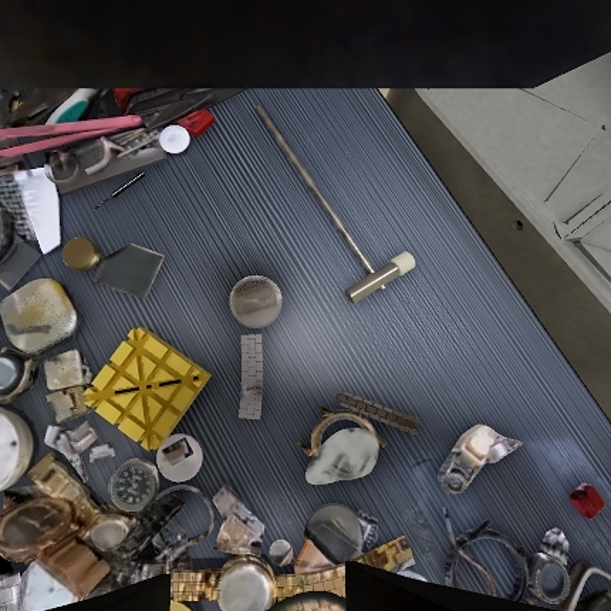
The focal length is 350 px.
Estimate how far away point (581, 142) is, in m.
0.25
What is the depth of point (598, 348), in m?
0.26
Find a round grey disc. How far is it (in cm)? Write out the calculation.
Pixel: (262, 296)
Opposite edges: (237, 283), (274, 320)
Apparent size = √((274 - 237)² + (320 - 283)²) = 52 px
True size ≈ 3.2 cm
Depth = focal length · true size / apparent size = 350 · 3.2 / 52 = 21.5 cm
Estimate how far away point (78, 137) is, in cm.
21.9
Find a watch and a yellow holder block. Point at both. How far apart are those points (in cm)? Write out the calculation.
Watch: pixel (104, 539), depth ≈ 19.2 cm
Yellow holder block: pixel (169, 380), depth ≈ 20.0 cm
Gap across the image ≈ 9.2 cm
Depth gap = 20.0 - 19.2 = 0.8 cm
Straight-line distance = √(gap across the image² + depth gap²) = √(9.2² + 0.8²) = 9.2 cm
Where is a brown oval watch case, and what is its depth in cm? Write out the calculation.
Pixel: (26, 527)
Opposite edges: (12, 507), (93, 588)
Apparent size = √((93 - 12)² + (588 - 507)²) = 115 px
True size ≈ 6.0 cm
Depth = focal length · true size / apparent size = 350 · 6.0 / 115 = 18.3 cm
